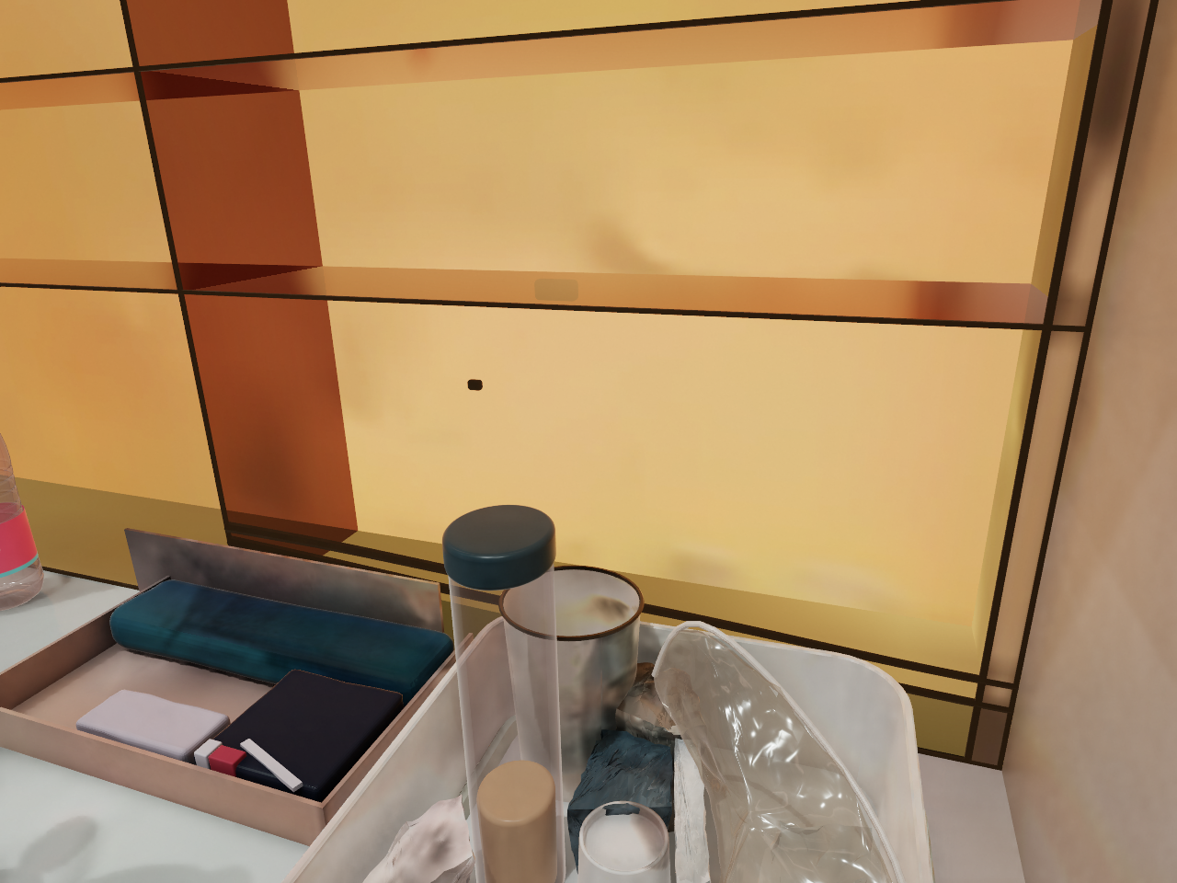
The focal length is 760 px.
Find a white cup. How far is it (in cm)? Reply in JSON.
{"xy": [641, 844], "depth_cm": 35.9}
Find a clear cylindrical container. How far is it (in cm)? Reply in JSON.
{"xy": [497, 692], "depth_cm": 33.5}
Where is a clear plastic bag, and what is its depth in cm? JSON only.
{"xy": [776, 769], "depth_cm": 32.4}
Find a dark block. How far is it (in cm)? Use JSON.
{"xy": [609, 761], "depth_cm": 40.4}
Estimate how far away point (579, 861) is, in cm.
35.6
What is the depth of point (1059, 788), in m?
0.364
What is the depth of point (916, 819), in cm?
33.6
